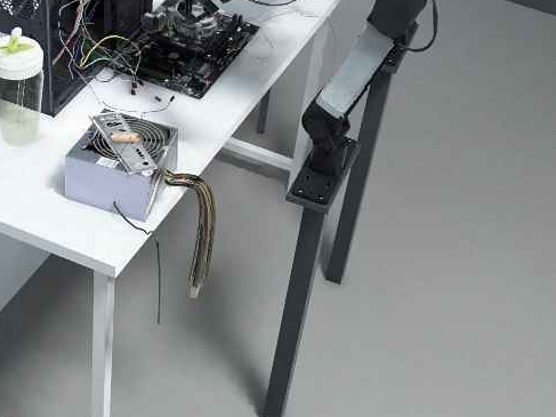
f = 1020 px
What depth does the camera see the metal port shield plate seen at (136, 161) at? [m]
1.7 metres.
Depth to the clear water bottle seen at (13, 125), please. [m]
1.8 metres.
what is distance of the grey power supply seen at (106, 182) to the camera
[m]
1.7 metres.
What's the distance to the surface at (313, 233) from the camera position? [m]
1.9 metres.
